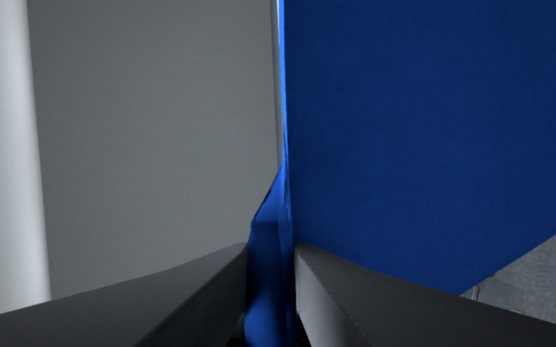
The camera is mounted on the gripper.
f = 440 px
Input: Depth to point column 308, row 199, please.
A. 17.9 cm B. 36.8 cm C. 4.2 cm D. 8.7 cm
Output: D. 8.7 cm
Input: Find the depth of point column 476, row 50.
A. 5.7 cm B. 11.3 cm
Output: B. 11.3 cm
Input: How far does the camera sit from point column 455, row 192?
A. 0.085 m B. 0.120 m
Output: B. 0.120 m
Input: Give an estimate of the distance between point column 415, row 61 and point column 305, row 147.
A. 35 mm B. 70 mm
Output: A. 35 mm
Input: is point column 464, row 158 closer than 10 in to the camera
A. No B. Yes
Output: B. Yes
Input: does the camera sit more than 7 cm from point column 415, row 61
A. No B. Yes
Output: B. Yes
